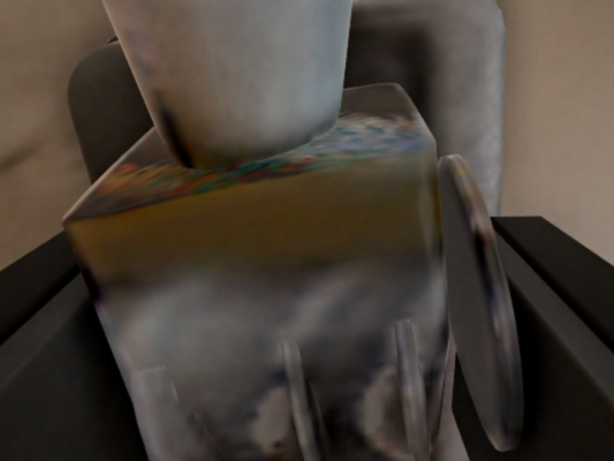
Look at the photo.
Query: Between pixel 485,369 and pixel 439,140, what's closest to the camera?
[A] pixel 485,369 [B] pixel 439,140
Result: A
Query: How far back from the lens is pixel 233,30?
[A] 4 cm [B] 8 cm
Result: A
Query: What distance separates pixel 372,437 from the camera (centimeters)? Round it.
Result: 5 cm
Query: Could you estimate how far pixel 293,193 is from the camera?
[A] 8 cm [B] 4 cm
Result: B
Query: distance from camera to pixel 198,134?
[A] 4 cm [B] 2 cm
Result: A
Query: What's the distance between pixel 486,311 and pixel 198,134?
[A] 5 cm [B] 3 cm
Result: B
